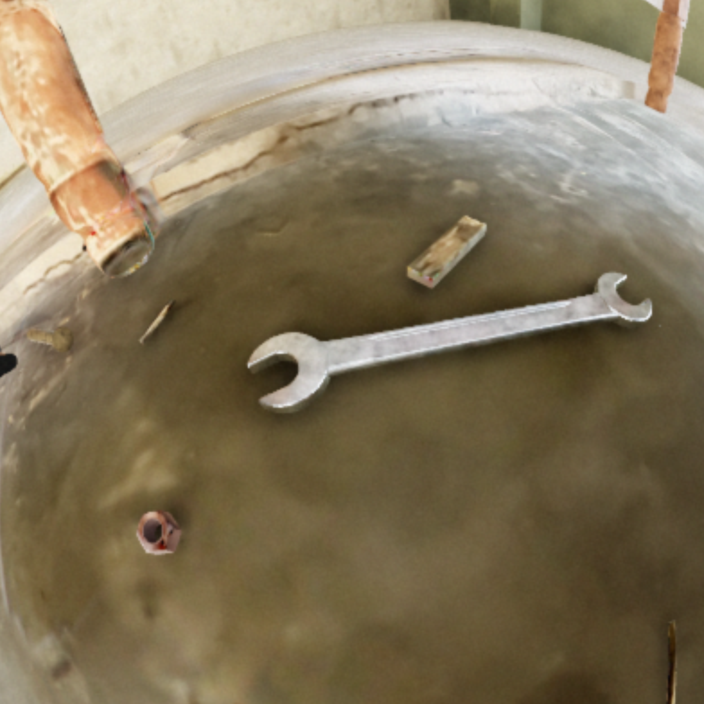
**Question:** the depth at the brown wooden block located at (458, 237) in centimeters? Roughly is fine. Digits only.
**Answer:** 17

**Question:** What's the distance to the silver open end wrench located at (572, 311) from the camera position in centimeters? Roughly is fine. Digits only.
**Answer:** 14

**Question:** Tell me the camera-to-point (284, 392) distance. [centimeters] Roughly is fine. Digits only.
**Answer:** 13

